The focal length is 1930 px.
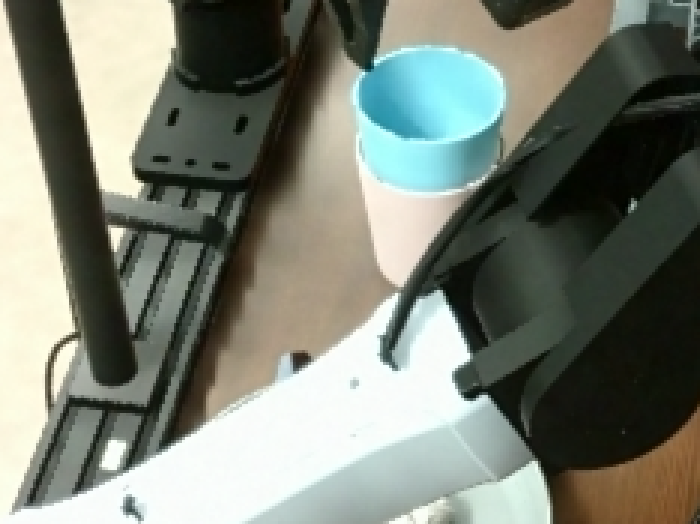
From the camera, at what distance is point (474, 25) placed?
1.202 m

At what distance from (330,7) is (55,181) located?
5.91 inches

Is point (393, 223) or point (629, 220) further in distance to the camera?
point (393, 223)

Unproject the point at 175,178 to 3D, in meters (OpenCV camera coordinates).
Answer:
(-0.096, -0.046, 1.066)

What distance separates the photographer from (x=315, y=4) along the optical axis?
3.875ft

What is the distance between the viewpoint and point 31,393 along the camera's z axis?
1.991 meters

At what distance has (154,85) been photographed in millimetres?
2343

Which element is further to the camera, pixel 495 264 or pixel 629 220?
pixel 495 264

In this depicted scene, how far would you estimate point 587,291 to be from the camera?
62.2 centimetres

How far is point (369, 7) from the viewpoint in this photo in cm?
85.6

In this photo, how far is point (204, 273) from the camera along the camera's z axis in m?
1.033

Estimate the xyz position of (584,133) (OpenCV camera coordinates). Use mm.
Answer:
(78, -43, 645)

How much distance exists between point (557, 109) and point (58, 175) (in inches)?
11.09

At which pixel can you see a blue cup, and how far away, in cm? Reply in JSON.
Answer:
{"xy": [438, 112], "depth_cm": 101.8}

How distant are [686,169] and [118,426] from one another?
425 mm

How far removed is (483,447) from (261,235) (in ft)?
1.420

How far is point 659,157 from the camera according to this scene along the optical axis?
0.653 m
